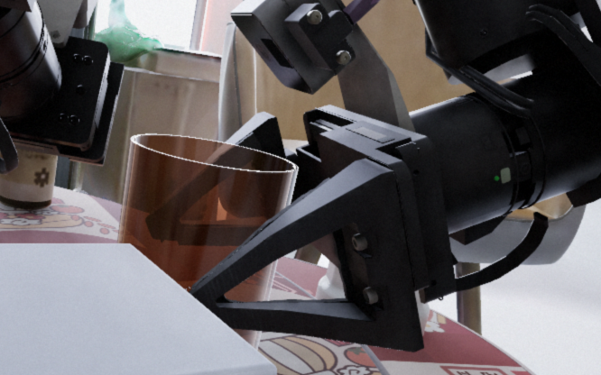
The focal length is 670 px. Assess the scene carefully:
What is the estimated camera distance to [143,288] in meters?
0.18

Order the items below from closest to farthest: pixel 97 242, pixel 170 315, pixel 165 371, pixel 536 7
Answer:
pixel 165 371 → pixel 170 315 → pixel 536 7 → pixel 97 242

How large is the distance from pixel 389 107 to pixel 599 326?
5.583 feet

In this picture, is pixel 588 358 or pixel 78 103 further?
pixel 588 358

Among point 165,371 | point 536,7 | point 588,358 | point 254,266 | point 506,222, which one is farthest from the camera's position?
point 588,358

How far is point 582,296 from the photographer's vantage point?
199.4cm

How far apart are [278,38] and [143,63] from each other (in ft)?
5.91

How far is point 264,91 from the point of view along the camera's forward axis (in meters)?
1.14

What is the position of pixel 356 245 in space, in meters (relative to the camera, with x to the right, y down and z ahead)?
(0.019, 0.020, 0.228)

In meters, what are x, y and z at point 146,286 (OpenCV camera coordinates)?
(-0.044, 0.028, 0.187)

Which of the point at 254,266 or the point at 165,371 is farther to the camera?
the point at 254,266

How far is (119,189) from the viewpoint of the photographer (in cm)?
184.6

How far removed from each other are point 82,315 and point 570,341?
164.3 cm

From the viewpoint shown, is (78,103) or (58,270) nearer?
(58,270)

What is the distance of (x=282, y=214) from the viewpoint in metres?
0.23

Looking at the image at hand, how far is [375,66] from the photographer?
26.8 centimetres

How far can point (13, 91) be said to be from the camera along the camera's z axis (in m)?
0.33

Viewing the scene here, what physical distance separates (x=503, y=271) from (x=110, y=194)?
169.1cm

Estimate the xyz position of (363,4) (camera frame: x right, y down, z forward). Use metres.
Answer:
(0.022, -0.065, 0.242)

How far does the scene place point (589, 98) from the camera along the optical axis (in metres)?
0.30

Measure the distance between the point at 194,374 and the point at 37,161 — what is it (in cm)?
34.6

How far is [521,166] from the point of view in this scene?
285 millimetres
